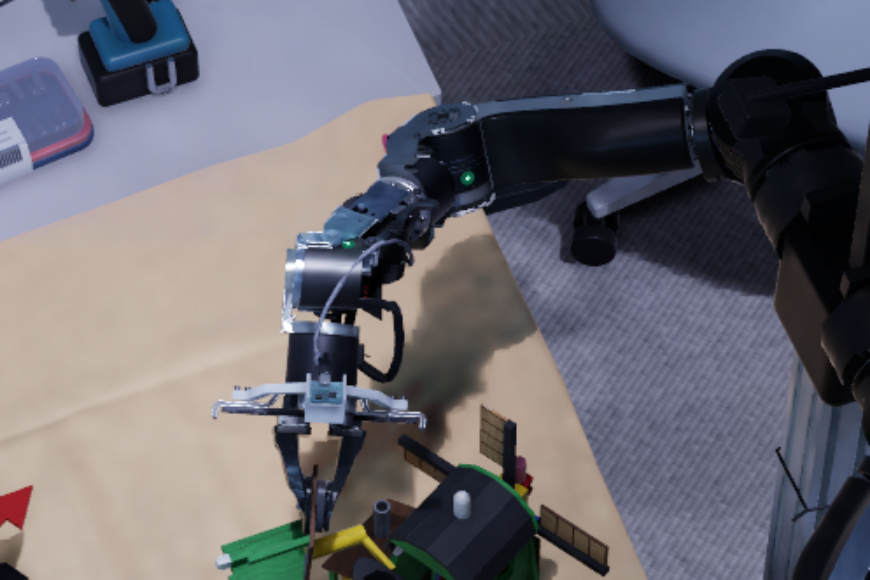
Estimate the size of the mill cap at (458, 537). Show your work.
Physical size ≈ 9.8 cm
Edge pixels: (430, 568), (509, 485)
Apparent size = sqrt((509 - 430)^2 + (568 - 485)^2) = 115 px
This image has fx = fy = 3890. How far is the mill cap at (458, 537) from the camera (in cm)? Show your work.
Distance = focal length * physical size / apparent size = 3890 * 9.8 / 115 = 331.5 cm
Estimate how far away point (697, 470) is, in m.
4.390
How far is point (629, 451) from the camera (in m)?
4.404
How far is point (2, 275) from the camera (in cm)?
364.7
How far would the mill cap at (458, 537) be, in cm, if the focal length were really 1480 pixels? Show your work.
Distance = focal length * physical size / apparent size = 1480 * 9.8 / 115 = 126.1 cm
